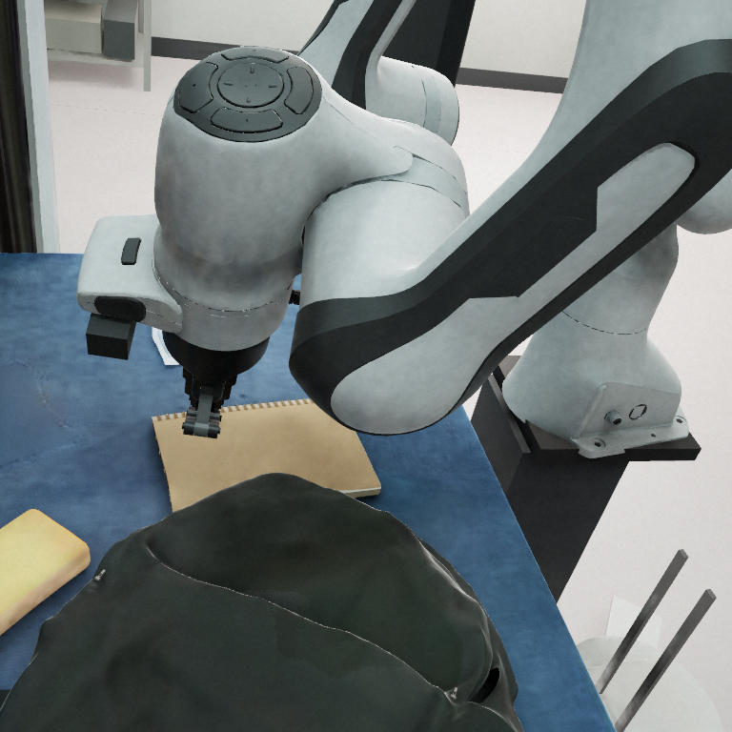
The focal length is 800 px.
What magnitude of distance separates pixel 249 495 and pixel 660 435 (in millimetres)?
503

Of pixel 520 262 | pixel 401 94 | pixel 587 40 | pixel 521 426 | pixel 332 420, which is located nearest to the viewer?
pixel 587 40

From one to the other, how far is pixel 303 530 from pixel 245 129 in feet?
1.275

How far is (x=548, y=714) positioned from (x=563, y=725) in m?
0.014

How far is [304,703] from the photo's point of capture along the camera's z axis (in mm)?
570

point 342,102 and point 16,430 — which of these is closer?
point 342,102

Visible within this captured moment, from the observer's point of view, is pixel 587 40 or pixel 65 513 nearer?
pixel 587 40

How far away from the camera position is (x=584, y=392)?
0.865 metres

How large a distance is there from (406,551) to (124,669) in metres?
0.236

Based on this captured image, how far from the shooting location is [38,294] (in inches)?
38.26

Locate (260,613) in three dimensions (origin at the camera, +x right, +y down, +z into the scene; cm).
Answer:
(-7.8, 18.4, 59.9)

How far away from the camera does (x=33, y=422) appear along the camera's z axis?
80.2 centimetres

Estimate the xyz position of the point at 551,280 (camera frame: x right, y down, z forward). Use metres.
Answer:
(0.080, -0.037, 0.345)

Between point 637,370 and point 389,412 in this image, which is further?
point 637,370

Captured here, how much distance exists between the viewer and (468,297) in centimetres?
35.0

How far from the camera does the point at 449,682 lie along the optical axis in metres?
0.600

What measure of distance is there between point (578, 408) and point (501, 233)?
1.918ft

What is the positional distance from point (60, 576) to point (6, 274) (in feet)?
1.607

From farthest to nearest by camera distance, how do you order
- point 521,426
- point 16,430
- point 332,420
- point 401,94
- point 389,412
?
1. point 521,426
2. point 332,420
3. point 16,430
4. point 401,94
5. point 389,412

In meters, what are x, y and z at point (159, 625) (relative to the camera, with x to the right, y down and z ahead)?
(-0.149, 0.187, 0.580)

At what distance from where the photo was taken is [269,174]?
15.22 inches

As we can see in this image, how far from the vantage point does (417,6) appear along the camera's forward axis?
1734 millimetres

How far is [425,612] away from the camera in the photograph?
2.076ft
